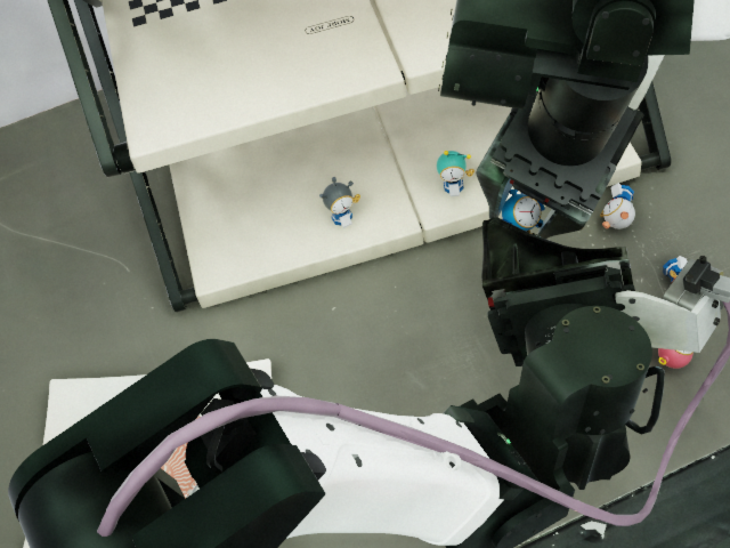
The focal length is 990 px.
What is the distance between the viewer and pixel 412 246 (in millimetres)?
988

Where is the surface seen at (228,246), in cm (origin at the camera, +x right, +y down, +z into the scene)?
(-13.5, -2.8, 99.3)

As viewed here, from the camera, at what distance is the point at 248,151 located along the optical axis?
106.5cm

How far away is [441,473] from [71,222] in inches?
26.52

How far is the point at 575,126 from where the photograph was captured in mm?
630

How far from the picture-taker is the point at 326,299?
0.97 metres

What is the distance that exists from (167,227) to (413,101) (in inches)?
11.65

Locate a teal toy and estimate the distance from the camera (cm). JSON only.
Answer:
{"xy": [455, 163], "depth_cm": 95.9}

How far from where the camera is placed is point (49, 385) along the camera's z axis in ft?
3.03

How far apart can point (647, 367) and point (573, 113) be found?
167 mm

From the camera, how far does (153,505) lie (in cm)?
43.5

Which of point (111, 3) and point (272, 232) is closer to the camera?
point (111, 3)

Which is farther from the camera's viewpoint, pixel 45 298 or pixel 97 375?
pixel 45 298

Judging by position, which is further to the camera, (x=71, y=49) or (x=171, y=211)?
(x=171, y=211)

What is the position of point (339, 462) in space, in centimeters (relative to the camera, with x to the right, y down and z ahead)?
(-1.2, 8.6, 45.4)

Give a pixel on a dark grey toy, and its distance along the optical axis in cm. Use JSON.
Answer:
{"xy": [333, 195], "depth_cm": 95.5}

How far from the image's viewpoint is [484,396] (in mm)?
888

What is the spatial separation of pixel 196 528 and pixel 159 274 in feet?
2.09

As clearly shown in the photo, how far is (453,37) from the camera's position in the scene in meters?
0.59
